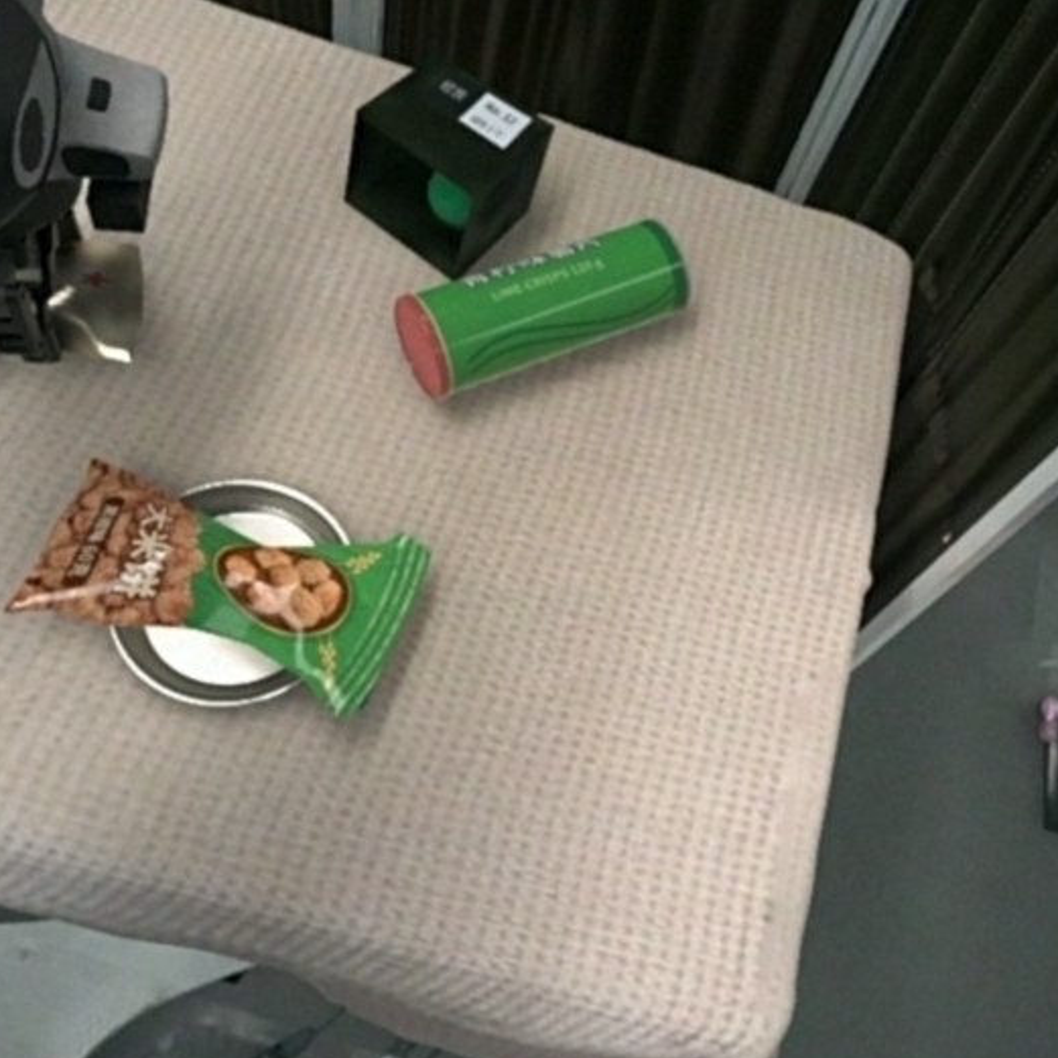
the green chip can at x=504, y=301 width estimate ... 68 mm
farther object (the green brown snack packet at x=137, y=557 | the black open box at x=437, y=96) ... the black open box
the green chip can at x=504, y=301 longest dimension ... 182 mm
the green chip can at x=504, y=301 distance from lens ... 800 mm
